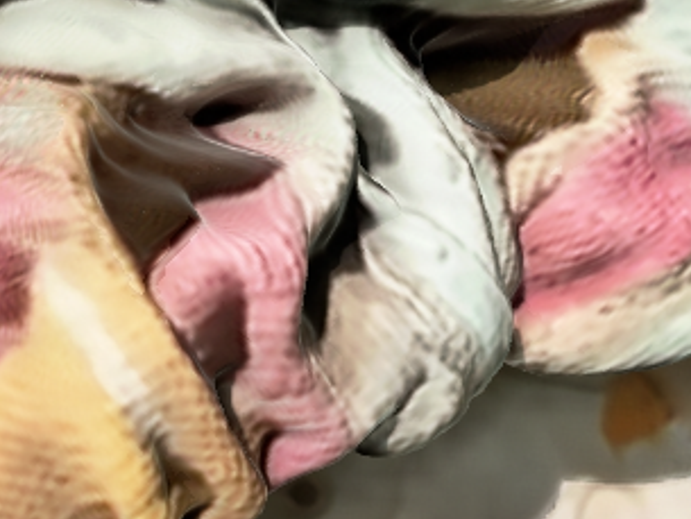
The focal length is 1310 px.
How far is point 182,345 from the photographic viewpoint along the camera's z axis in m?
0.234

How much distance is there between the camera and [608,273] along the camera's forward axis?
0.891ft

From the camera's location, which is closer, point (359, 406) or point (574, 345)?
point (359, 406)

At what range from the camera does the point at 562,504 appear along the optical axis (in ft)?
1.128

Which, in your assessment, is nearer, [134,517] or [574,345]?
[134,517]

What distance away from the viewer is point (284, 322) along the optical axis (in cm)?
23.7

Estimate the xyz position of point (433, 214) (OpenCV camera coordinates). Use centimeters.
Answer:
(1.8, -0.9, 26.1)

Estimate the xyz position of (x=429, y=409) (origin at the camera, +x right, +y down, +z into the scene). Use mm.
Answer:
(16, 29, 254)

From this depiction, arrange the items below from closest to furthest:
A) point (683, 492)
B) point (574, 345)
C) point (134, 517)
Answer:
1. point (134, 517)
2. point (574, 345)
3. point (683, 492)

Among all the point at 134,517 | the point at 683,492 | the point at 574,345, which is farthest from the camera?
the point at 683,492

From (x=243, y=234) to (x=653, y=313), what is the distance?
3.51 inches

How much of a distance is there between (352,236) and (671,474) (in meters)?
0.131

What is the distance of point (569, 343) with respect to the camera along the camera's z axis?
273 millimetres

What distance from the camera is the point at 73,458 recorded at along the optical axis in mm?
239

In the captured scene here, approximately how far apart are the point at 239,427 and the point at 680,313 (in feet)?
0.310

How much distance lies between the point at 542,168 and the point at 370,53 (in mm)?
45

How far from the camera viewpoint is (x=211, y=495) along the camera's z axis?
24.1 centimetres

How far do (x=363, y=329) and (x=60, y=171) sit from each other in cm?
6.4

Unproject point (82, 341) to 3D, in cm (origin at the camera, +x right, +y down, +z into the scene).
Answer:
(-4.7, 1.4, 23.6)

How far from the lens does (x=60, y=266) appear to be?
9.58 inches

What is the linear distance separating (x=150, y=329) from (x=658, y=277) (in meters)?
0.106

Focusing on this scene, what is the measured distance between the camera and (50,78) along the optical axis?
277 millimetres
